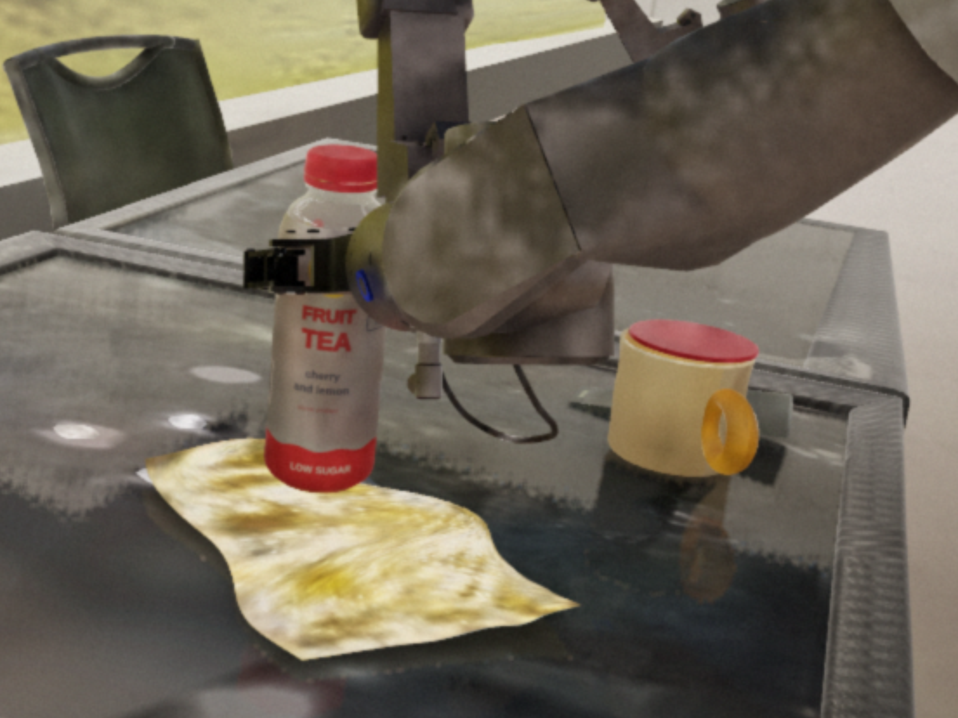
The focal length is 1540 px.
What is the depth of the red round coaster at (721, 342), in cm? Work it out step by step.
Real size ≈ 8.9 cm
Edge pixels: (628, 330), (758, 352)
Size in the image = √((758 − 628)² + (352 − 330)²) = 132 px
Distance from the camera = focal length × real size / size in the image = 1540 × 8.9 / 132 = 103.8 cm
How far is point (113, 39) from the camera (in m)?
1.96
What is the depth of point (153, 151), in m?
2.02
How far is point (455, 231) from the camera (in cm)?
49.4
